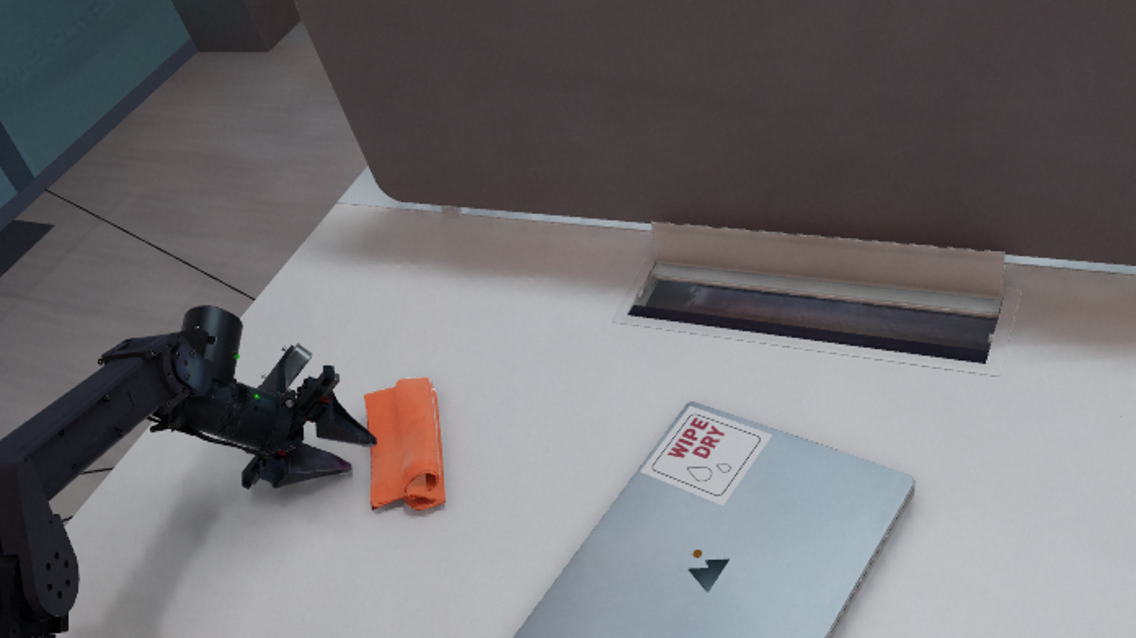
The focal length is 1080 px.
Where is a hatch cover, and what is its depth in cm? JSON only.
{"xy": [932, 279], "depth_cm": 109.0}
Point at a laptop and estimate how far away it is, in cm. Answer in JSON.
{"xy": [689, 586], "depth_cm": 90.7}
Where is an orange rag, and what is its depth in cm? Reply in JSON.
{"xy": [413, 446], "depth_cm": 109.8}
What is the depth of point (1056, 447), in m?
0.929
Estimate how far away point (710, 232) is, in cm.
118.9
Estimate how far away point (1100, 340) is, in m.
0.997
